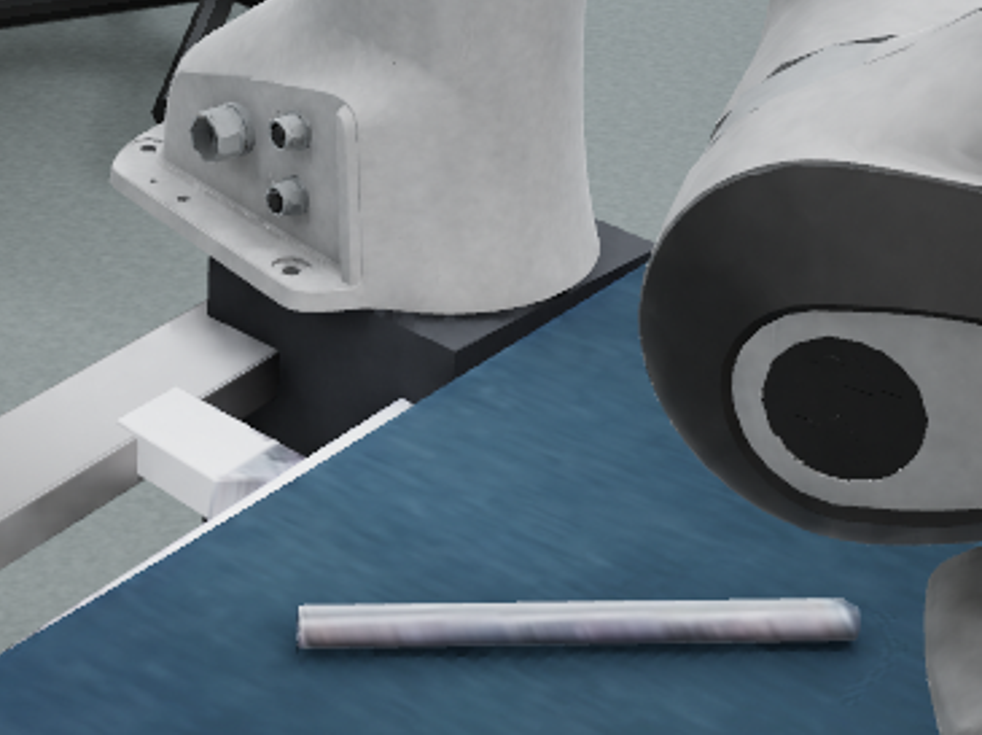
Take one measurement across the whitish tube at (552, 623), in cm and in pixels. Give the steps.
Real size ≈ 18.9 cm
Edge pixels: (296, 627), (860, 619)
Apparent size = √((860 - 296)² + (627 - 619)²) = 564 px
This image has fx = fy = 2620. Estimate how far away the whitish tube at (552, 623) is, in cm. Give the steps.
Depth = focal length · real size / apparent size = 2620 · 18.9 / 564 = 87.8 cm
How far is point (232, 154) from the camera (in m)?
1.11
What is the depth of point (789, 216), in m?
0.50
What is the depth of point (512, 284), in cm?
108.3
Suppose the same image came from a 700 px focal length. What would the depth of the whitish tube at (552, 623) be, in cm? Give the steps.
Depth = focal length · real size / apparent size = 700 · 18.9 / 564 = 23.5 cm
